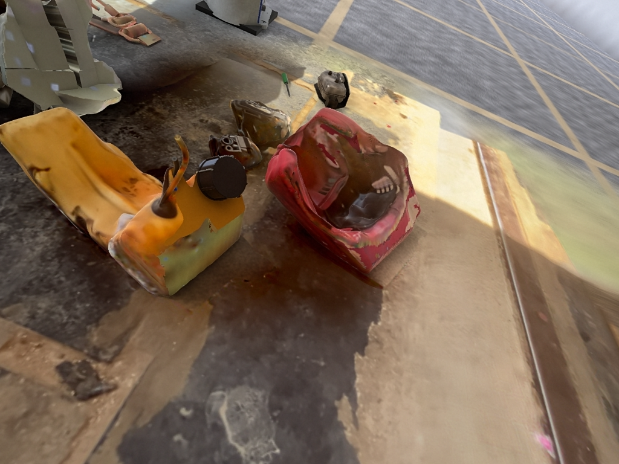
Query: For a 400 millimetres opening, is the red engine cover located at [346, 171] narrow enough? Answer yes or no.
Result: Yes
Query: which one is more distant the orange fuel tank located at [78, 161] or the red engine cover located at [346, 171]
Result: red engine cover
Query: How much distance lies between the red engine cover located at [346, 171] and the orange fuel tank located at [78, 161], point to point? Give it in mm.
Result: 358
